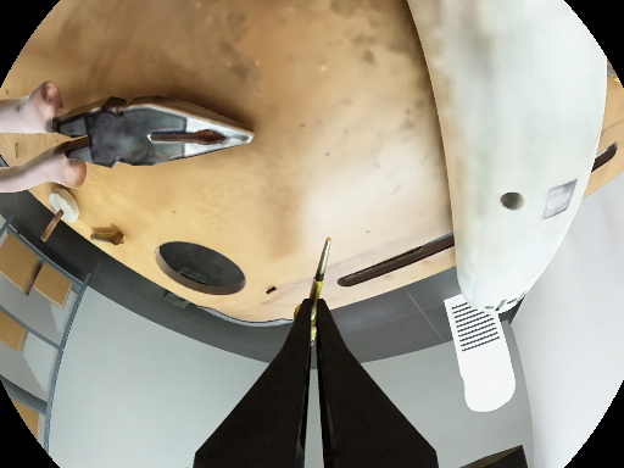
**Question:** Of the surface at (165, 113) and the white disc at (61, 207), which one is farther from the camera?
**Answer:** white disc at (61, 207)

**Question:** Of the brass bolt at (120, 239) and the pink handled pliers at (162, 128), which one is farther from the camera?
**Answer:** brass bolt

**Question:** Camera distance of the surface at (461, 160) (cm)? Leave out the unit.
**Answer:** 7.0

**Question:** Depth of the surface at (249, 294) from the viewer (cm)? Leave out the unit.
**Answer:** 20.7

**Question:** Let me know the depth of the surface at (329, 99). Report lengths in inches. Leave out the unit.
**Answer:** 3.3

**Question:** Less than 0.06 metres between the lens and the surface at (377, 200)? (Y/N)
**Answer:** N

